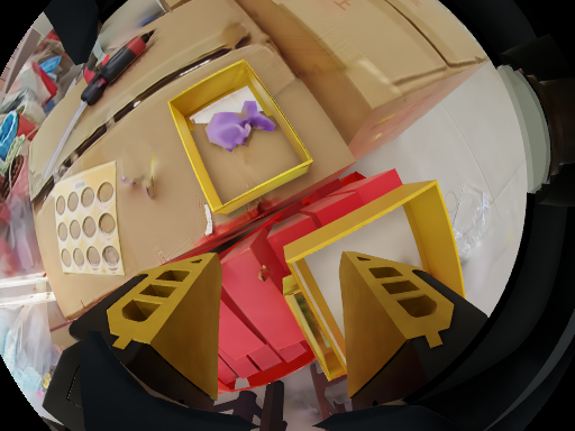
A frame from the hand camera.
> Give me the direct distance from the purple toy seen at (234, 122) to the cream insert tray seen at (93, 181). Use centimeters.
The distance is about 28.3 cm.
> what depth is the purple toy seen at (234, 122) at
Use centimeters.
Around 26.3 cm.
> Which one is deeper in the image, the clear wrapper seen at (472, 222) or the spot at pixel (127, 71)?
Looks like the clear wrapper seen at (472, 222).
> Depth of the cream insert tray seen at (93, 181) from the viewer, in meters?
0.281 m or so.
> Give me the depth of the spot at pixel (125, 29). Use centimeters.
About 32.2 cm.
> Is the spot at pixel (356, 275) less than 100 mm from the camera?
Yes
